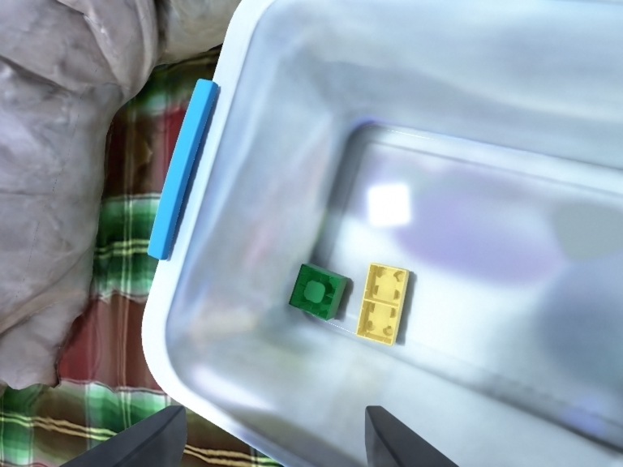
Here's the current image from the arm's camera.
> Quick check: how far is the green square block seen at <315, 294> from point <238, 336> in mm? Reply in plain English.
About 62mm apart.
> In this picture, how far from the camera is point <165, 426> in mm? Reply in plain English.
86mm or so.
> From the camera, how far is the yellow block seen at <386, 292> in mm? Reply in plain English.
The camera is 235mm from the yellow block seen at <386, 292>.
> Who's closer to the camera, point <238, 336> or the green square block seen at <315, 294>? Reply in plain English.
It looks like point <238, 336> is nearer.
